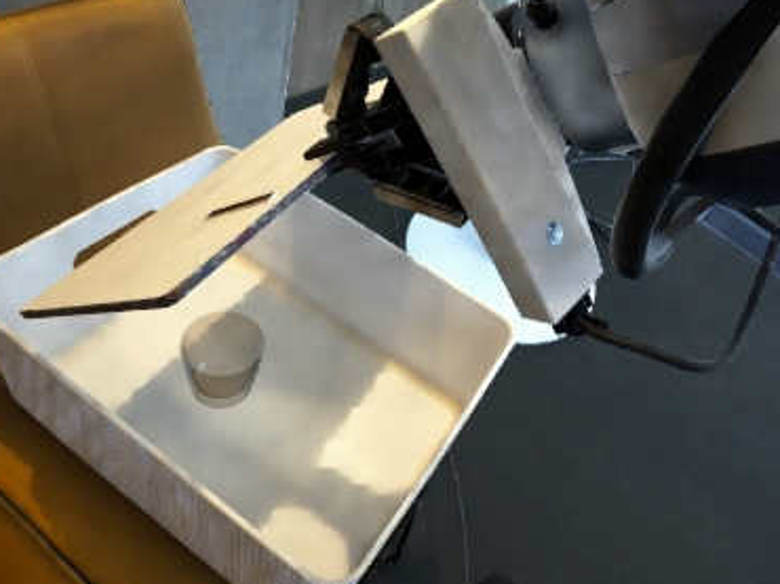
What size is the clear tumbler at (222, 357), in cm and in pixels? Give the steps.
Physical size ~ 9.3 cm
Edges: (222, 312), (222, 408)
Size in the image = 408 - 312 = 96 px
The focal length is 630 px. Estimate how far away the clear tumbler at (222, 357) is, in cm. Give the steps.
Depth = focal length * physical size / size in the image = 630 * 9.3 / 96 = 61.0 cm
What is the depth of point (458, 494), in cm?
137.3
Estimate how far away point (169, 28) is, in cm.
67.0
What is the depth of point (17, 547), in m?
0.509
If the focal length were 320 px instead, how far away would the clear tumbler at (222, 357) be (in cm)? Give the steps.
Depth = focal length * physical size / size in the image = 320 * 9.3 / 96 = 31.0 cm
